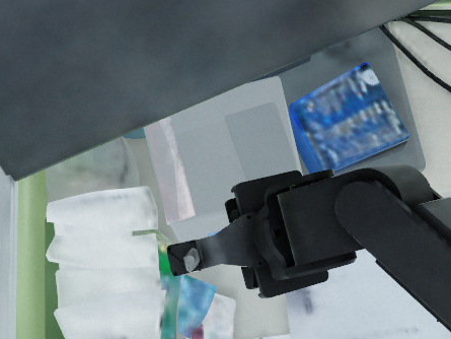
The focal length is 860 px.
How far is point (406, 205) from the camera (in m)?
0.61
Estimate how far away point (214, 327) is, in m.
0.80
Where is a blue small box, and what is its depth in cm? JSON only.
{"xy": [332, 116], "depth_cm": 86.7}
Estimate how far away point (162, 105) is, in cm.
71.7
